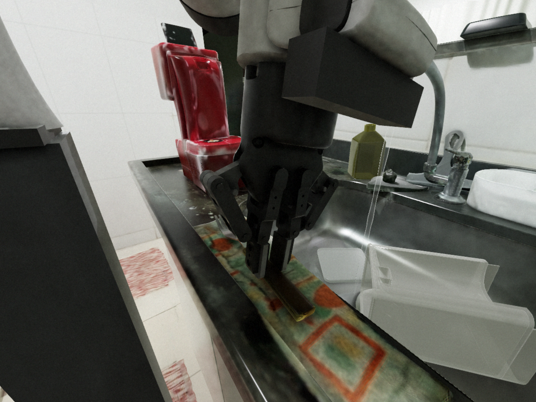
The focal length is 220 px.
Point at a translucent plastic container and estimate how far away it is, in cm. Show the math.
Pixel: (416, 285)
Edges: (446, 366), (472, 257)
Size in the image = sqrt((472 - 446)^2 + (366 - 257)^2) = 112 px
Actual size: about 14.9 cm
Depth = focal length * actual size / size in the image = 220 * 14.9 / 112 = 29.3 cm
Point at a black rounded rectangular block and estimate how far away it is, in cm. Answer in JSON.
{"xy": [514, 23], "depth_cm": 37.6}
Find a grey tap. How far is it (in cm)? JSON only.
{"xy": [434, 76], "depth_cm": 33.2}
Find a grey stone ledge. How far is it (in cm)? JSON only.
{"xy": [498, 41], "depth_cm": 41.4}
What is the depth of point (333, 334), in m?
0.17
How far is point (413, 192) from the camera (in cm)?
48.5
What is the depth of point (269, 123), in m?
0.15
